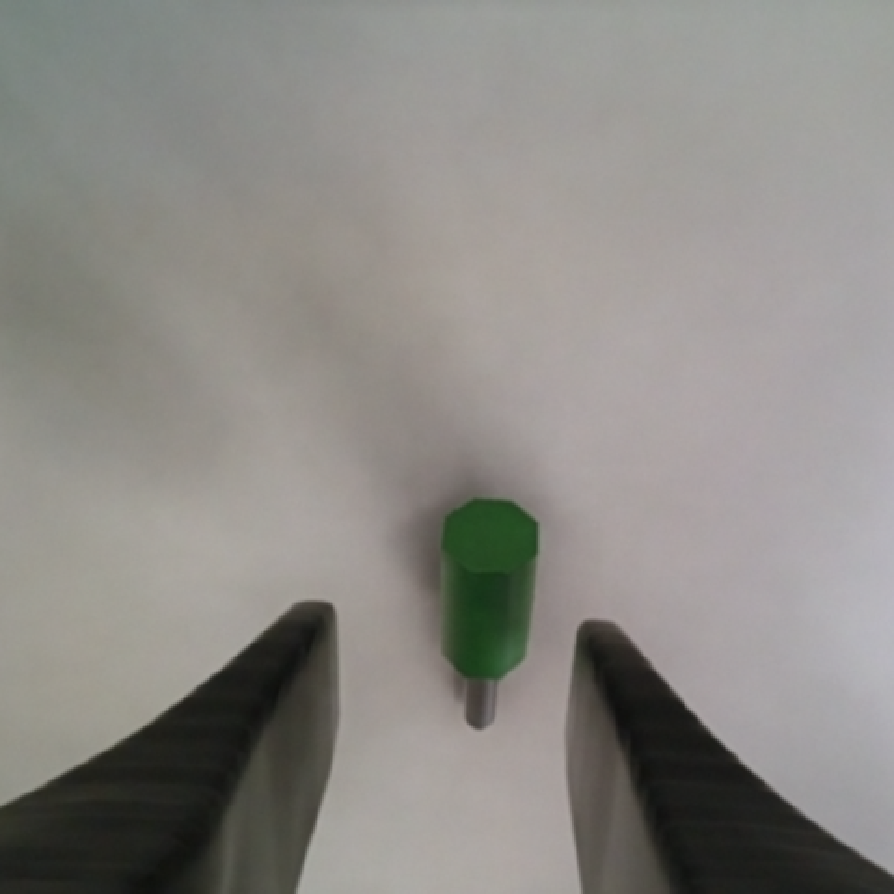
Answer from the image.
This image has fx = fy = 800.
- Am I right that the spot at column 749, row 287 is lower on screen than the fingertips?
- No.
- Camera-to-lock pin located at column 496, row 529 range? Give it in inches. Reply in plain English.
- The lock pin located at column 496, row 529 sits about 4.6 inches away.
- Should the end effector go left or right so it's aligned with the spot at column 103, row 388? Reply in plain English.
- Confirmed: left.
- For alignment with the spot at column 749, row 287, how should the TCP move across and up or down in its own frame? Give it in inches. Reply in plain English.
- The in-plane displacement from the gripper axis to the spot at column 749, row 287 amounts to 1.6 inches to the right and 2.1 inches up.
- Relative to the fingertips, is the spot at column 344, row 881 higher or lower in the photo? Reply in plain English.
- In the photo, the spot at column 344, row 881 appears lower than the fingertips.
